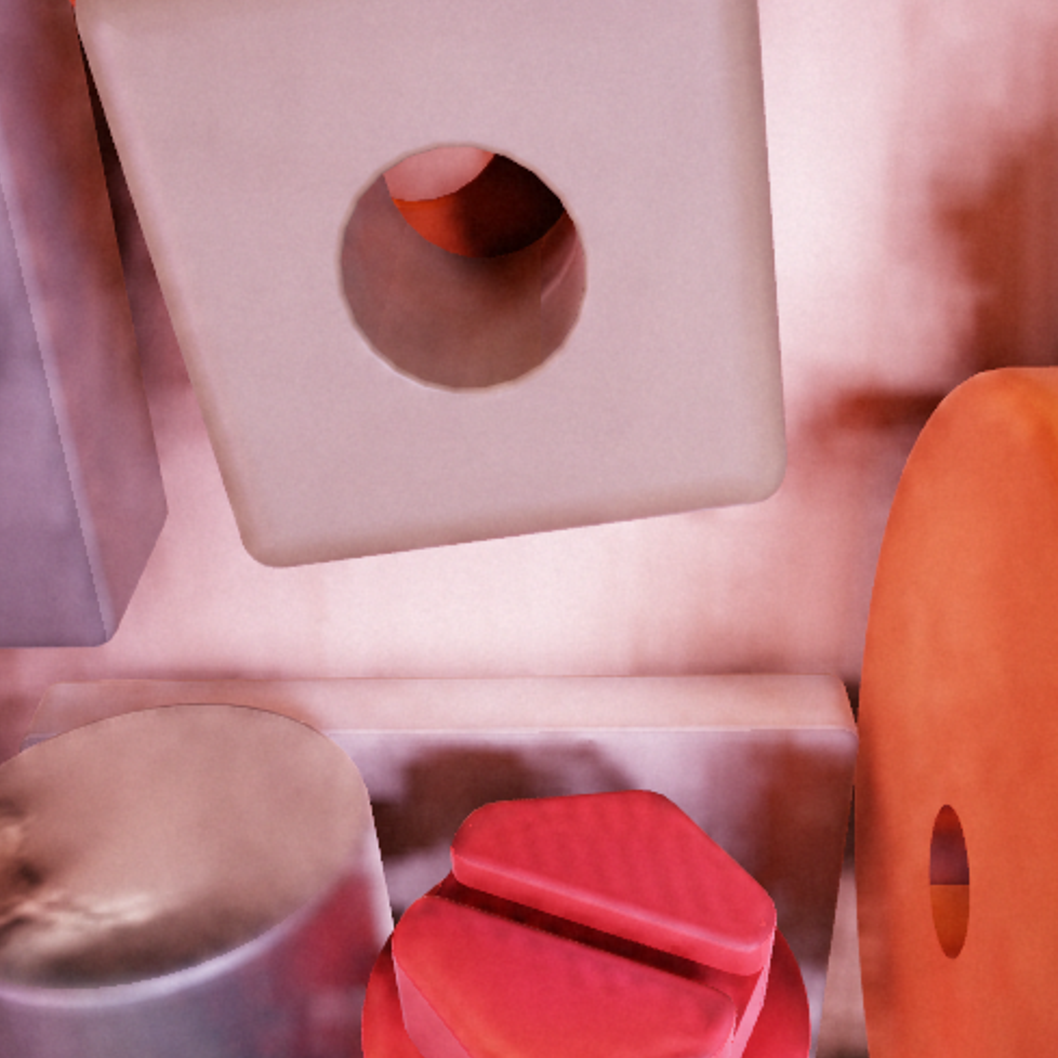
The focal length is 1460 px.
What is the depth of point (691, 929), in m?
0.104
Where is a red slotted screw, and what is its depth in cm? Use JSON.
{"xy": [511, 1039], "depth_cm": 9.7}
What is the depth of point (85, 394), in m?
0.104
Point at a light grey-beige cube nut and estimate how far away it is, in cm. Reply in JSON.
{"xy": [282, 126], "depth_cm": 6.3}
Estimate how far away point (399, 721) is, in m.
0.132
